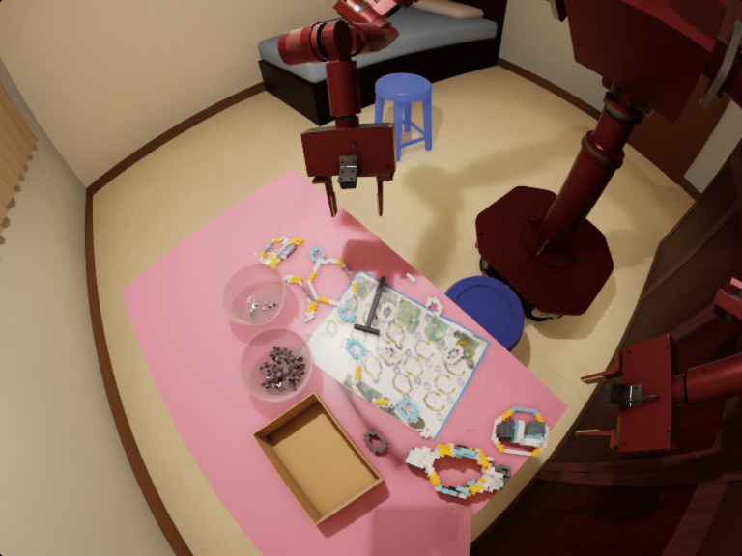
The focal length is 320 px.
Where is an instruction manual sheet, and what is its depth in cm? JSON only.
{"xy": [423, 361], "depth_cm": 56.6}
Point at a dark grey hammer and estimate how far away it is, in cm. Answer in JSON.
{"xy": [370, 318], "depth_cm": 60.6}
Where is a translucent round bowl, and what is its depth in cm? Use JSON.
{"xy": [261, 350], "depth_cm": 56.4}
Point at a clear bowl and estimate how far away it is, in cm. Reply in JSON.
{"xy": [272, 291], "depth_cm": 65.3}
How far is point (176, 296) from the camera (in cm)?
66.0
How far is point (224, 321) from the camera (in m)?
0.624
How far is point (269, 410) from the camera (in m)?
0.530
